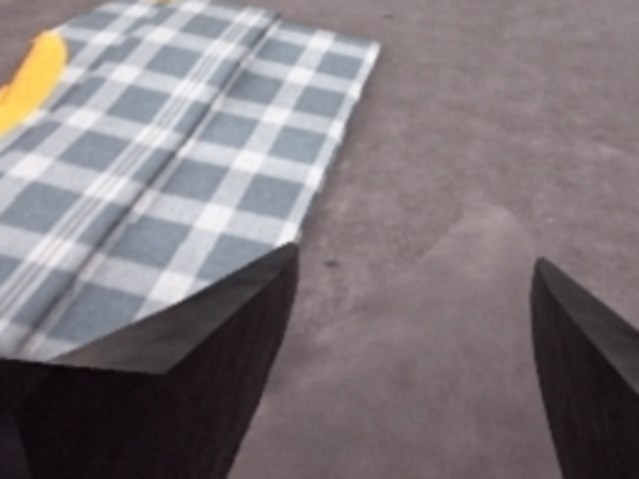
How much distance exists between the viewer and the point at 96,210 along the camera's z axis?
260 millimetres

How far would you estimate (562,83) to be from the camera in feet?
1.116

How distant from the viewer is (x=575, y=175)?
28.6 centimetres

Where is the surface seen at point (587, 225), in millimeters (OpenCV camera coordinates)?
(137, -7, 264)

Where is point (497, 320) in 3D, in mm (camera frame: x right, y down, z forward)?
(78, 34, 234)

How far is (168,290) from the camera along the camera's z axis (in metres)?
0.240

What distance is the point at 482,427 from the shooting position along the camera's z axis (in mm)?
208

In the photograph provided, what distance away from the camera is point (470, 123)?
0.317 meters

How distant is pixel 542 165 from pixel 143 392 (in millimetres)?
270

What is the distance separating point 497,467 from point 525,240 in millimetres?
107

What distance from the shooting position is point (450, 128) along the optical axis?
31.4cm

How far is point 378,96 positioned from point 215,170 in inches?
4.65

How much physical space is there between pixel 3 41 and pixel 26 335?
26.0 centimetres

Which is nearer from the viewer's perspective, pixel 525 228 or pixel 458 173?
pixel 525 228

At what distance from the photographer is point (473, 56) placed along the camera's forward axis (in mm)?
363

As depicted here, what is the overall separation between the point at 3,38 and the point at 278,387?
12.87 inches

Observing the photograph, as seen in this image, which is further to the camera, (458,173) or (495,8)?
(495,8)

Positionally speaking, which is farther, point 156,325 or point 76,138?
point 76,138

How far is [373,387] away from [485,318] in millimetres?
58

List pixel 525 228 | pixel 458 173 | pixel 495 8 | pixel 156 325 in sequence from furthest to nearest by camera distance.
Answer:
pixel 495 8 → pixel 458 173 → pixel 525 228 → pixel 156 325

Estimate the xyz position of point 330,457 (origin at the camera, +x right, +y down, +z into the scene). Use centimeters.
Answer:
(0.5, 7.6, 20.5)

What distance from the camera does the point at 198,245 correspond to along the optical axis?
254 millimetres

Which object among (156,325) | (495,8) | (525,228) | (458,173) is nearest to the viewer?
(156,325)
